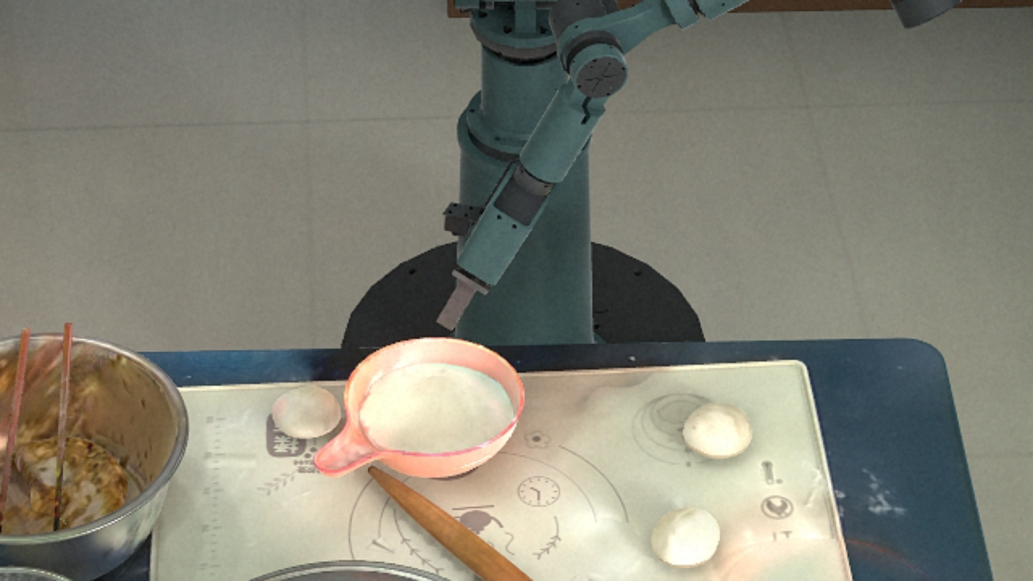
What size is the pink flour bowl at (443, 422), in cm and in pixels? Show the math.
True size ~ 16.9 cm
Edges: (345, 407), (522, 407)
Size in the image = 522 - 345 = 177 px
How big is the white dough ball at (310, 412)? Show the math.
True size ~ 6.5 cm
Edges: (273, 412), (340, 412)
Size in the image = 340 - 273 = 67 px
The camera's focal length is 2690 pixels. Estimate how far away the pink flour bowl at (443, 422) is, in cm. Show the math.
Depth = focal length * true size / size in the image = 2690 * 16.9 / 177 = 256.8 cm
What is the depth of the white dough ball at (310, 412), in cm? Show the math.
Depth = focal length * true size / size in the image = 2690 * 6.5 / 67 = 261.0 cm
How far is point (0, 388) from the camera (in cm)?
256.0
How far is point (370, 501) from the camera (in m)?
2.539
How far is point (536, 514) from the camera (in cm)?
252.7
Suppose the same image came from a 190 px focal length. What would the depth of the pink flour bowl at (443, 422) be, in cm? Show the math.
Depth = focal length * true size / size in the image = 190 * 16.9 / 177 = 18.1 cm
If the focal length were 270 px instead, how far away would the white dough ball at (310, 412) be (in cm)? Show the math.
Depth = focal length * true size / size in the image = 270 * 6.5 / 67 = 26.2 cm
